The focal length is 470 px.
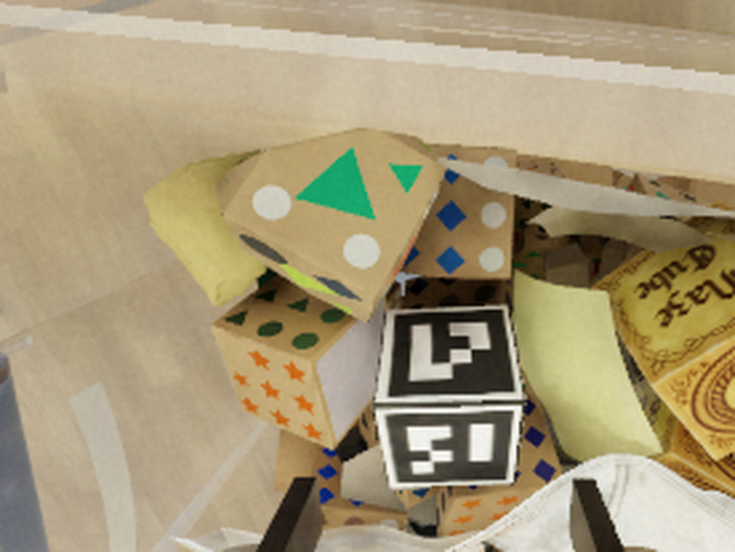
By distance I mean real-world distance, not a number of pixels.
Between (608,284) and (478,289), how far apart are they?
6.9 cm

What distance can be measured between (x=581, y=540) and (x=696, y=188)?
220mm

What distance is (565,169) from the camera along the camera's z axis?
0.24 m

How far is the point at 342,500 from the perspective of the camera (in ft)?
0.85

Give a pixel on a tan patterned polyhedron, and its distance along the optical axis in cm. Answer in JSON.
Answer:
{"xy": [299, 214], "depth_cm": 16.7}

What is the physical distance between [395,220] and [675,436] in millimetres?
142

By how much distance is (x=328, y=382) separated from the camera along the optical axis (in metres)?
0.21

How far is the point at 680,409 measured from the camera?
139 mm

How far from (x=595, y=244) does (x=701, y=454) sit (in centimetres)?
11.1

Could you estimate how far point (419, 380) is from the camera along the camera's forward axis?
180 mm

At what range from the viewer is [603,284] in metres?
0.18

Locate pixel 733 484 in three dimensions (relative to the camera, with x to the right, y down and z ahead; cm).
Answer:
(14.7, 8.4, 15.8)

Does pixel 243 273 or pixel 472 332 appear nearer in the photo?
pixel 472 332

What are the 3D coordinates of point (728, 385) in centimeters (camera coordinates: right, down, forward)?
(11.9, 3.6, 13.3)

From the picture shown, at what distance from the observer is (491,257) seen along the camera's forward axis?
0.687 feet

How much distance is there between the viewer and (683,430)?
0.558 feet
